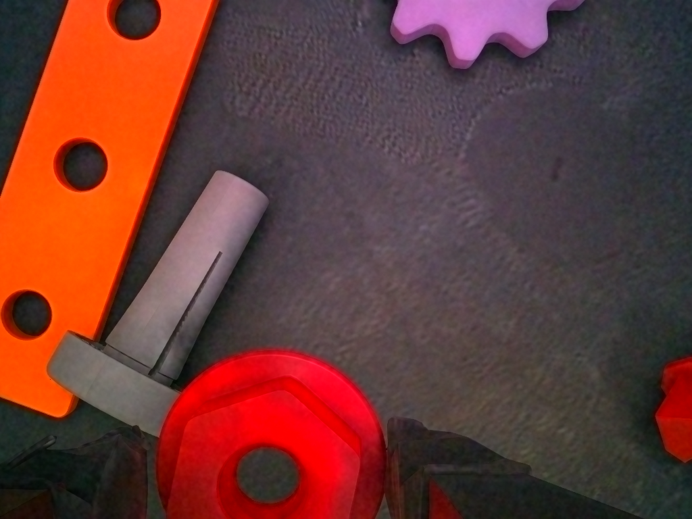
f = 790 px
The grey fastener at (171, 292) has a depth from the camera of 0.16 m.
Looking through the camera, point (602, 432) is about 0.19 m away.
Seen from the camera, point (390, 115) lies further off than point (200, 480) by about 0.08 m.
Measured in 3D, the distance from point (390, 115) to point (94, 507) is 0.12 m.
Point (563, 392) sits 0.19 m from the camera.
